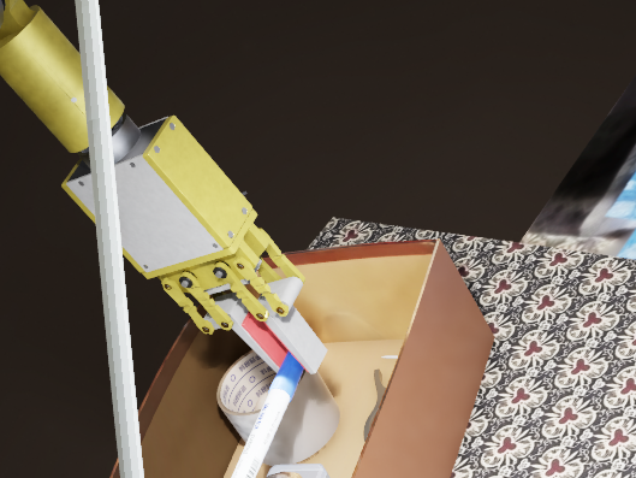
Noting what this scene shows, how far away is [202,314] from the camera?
4.436ft

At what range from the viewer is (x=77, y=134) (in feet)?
3.57

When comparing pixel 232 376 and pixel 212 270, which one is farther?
pixel 232 376

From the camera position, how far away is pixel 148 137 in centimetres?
110.0

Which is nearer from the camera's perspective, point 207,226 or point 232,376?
point 207,226

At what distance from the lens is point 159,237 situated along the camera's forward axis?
1.14 m

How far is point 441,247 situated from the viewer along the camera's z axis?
127.7 cm

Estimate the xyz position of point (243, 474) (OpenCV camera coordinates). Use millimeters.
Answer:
(-50, 158, 1127)

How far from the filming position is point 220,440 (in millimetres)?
1356

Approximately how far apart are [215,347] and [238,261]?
0.25 metres

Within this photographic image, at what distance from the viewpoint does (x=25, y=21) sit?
3.489 ft

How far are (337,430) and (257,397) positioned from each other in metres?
0.08

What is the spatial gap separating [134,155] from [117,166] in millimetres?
16

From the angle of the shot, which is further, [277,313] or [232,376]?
[232,376]

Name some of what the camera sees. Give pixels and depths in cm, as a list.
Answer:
- whiteboard marker [248,472]: 112.9 cm

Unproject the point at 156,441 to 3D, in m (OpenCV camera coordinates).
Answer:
(-0.124, 0.155, 1.287)

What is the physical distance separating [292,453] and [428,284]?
18.1cm

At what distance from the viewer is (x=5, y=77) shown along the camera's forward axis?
3.530 feet
